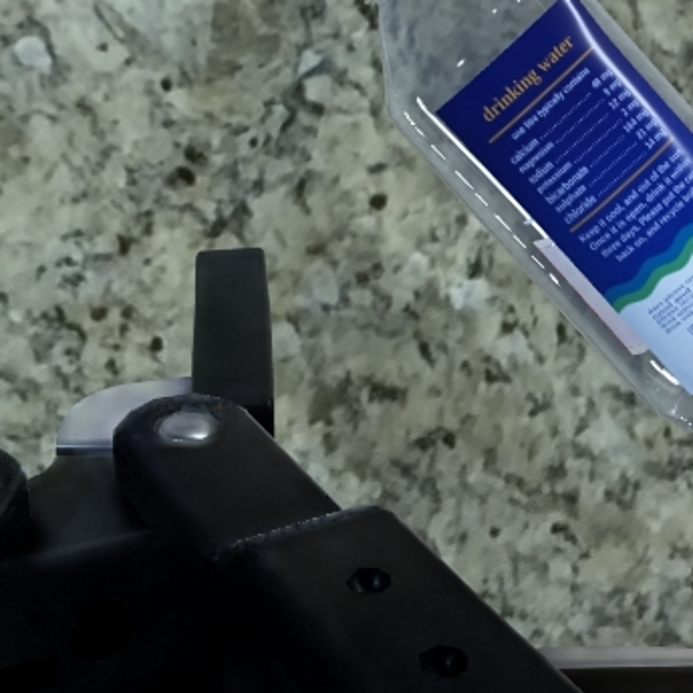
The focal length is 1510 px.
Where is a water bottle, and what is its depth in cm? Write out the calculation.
Pixel: (557, 107)
Edge pixels: (507, 252), (681, 96)
Apparent size = √((681 − 507)² + (252 − 96)²) = 234 px
Actual size ≈ 6.3 cm
Distance = focal length × actual size / apparent size = 1510 × 6.3 / 234 = 40.7 cm
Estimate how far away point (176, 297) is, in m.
0.47
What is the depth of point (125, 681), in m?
0.12
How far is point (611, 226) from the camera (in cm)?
40.5
